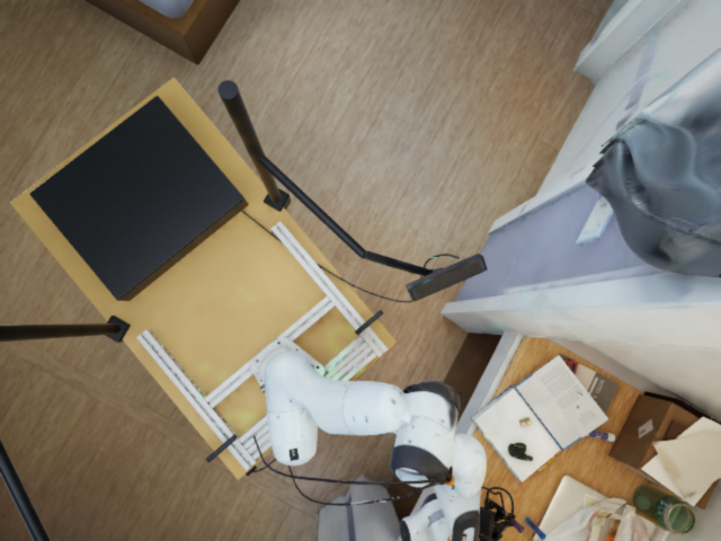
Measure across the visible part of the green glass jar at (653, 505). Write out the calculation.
True span ≈ 9.6 cm
Edge pixels: (647, 519), (662, 489)
Span in pixels = √((662 − 647)² + (519 − 489)²) = 34 px
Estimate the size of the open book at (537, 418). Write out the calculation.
True span ≈ 31.8 cm
Edge pixels: (495, 450), (582, 385)
Span in pixels = √((582 − 495)² + (450 − 385)²) = 109 px
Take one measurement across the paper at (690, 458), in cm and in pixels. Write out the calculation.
True span ≈ 14.7 cm
Edge pixels: (686, 437), (697, 492)
Span in pixels = √((697 − 686)² + (492 − 437)²) = 56 px
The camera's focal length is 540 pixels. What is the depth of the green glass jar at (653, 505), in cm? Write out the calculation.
Distance from the camera = focal length × true span ÷ span in pixels = 540 × 9.6 ÷ 34 = 152.5 cm
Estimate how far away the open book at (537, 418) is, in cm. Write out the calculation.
Distance from the camera = focal length × true span ÷ span in pixels = 540 × 31.8 ÷ 109 = 157.5 cm
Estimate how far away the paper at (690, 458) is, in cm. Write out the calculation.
Distance from the camera = focal length × true span ÷ span in pixels = 540 × 14.7 ÷ 56 = 141.8 cm
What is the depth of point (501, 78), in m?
2.51
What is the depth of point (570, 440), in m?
1.60
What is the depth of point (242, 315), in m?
1.64
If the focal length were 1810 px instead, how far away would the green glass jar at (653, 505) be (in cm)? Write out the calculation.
Distance from the camera = focal length × true span ÷ span in pixels = 1810 × 9.6 ÷ 34 = 511.1 cm
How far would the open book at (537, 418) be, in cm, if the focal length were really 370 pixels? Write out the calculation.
Distance from the camera = focal length × true span ÷ span in pixels = 370 × 31.8 ÷ 109 = 107.9 cm
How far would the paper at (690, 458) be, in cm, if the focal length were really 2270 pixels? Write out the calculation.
Distance from the camera = focal length × true span ÷ span in pixels = 2270 × 14.7 ÷ 56 = 595.9 cm
